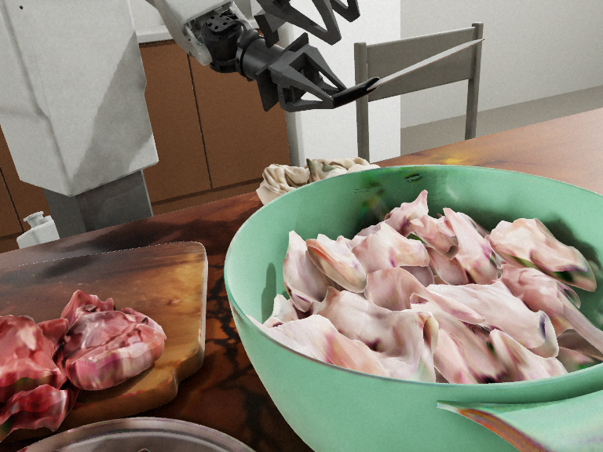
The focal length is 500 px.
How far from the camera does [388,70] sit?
127.6 cm

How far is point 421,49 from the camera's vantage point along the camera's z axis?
1.307m

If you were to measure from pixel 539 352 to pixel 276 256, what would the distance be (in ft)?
0.674

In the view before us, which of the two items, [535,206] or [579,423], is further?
[535,206]

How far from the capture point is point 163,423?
1.196ft

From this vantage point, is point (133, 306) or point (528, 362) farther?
point (133, 306)

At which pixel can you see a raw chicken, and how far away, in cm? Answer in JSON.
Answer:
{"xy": [330, 264], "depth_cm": 35.4}

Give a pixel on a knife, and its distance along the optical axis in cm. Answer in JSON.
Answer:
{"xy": [346, 96], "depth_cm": 61.6}

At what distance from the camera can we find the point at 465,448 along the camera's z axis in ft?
0.745

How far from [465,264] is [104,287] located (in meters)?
0.365

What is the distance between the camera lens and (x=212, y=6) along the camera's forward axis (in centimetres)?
74.0

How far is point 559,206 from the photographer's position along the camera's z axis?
15.59 inches

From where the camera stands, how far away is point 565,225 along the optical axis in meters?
0.394

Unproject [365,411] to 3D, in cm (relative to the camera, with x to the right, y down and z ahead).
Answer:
(3.0, 8.6, 23.0)

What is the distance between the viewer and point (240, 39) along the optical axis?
27.13 inches

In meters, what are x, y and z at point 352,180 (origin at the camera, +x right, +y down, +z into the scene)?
(0.047, -0.042, 0.450)

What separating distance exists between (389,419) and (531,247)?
20.6 cm

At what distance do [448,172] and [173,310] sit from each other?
11.30 inches

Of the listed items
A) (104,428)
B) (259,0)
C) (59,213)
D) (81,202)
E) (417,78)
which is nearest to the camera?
(104,428)
